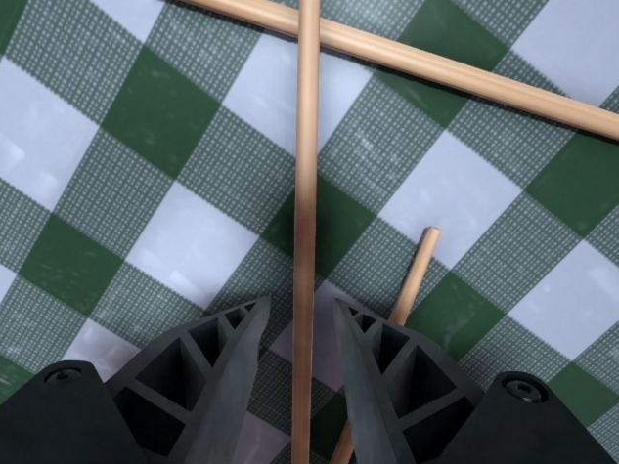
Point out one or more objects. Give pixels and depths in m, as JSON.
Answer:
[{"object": "wooden chopstick", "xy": [309, 165], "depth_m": 0.103}]

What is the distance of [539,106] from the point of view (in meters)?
0.103

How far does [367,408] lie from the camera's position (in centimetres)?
6.7

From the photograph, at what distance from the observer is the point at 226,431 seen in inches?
2.70

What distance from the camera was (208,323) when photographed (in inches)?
3.40

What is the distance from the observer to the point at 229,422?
7.0 centimetres

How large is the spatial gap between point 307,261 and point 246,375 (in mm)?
38

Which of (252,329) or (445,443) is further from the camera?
(252,329)

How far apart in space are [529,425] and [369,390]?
0.084 feet

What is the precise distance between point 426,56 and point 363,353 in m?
0.079

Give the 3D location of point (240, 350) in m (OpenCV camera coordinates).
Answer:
(-0.014, 0.025, 0.077)

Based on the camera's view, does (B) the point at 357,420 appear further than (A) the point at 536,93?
No

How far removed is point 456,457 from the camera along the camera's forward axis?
4.2 centimetres

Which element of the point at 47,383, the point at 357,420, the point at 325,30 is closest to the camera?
the point at 47,383

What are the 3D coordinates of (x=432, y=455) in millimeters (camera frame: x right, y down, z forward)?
(20, 37, 61)

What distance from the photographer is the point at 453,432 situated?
63 mm

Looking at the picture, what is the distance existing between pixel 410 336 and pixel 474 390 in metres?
0.019

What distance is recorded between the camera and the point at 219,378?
63 mm
